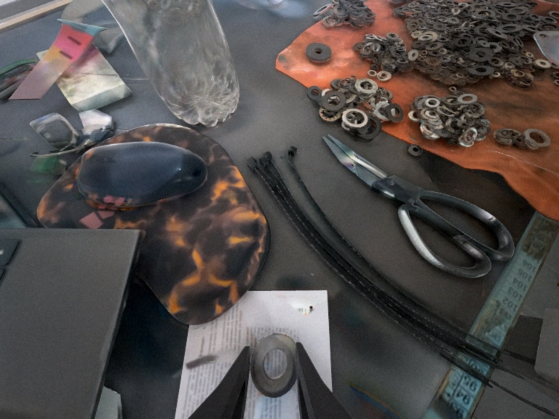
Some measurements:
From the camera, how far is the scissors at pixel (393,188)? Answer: 16.0 cm
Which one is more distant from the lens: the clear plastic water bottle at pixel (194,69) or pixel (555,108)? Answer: pixel (555,108)
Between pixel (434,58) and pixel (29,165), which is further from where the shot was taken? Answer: pixel (434,58)
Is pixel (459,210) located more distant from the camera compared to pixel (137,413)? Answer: yes
